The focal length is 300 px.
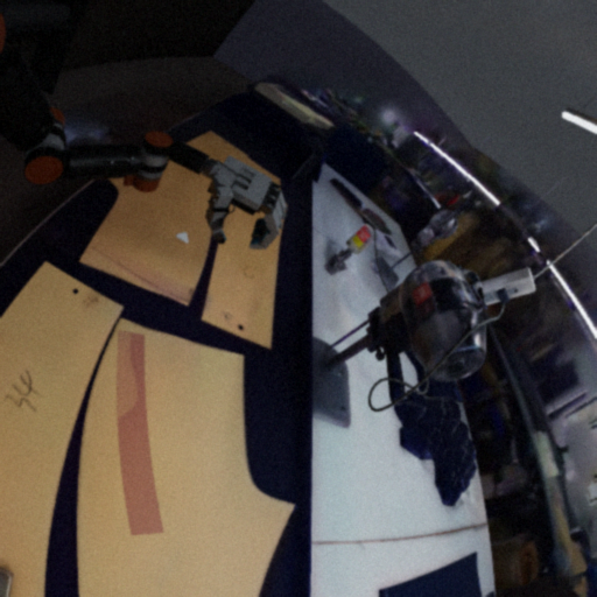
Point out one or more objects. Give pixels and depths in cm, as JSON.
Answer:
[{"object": "dark fabric sheet", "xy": [268, 127], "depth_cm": 164.4}, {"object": "reddish-brown translucent strip", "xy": [133, 353], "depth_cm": 50.3}]

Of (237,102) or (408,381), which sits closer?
(408,381)

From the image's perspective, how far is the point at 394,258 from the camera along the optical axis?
6.361ft

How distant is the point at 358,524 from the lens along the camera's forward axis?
58.1cm

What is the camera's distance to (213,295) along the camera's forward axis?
0.73m

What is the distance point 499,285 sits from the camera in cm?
55.6

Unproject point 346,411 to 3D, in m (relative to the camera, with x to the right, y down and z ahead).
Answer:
(0.129, 0.301, 0.771)

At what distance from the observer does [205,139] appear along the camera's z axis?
120.7 cm

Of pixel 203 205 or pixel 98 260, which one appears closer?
pixel 98 260

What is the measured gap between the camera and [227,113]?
5.208 feet

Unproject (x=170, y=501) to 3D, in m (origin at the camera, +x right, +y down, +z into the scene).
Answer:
(-0.208, 0.331, 0.389)

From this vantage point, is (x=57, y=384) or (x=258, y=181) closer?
(x=57, y=384)

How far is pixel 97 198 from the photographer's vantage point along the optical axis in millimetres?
639

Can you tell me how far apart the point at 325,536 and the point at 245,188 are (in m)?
0.77

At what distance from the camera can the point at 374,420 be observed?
2.790 feet

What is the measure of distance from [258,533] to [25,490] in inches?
15.81

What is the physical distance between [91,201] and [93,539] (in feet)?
2.39

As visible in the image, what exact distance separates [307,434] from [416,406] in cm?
48.5
